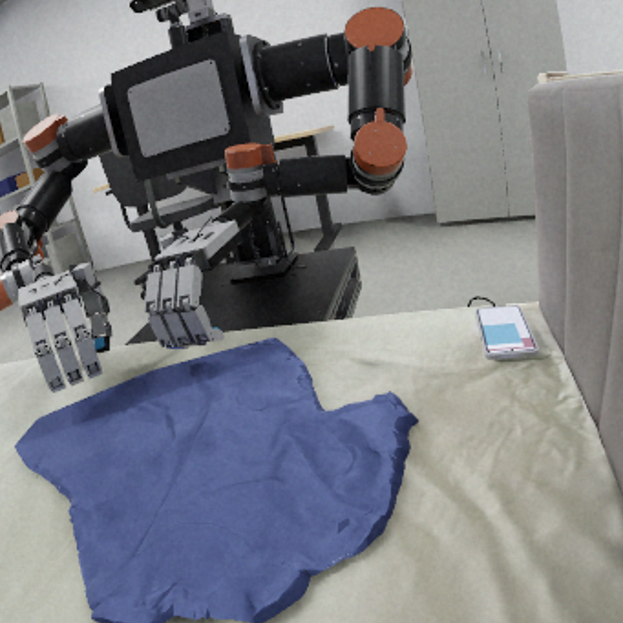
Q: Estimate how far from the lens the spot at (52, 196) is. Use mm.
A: approx. 1117 mm
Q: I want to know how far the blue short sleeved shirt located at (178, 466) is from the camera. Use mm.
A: approx. 506 mm
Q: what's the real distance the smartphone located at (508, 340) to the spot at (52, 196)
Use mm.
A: approx. 1127 mm
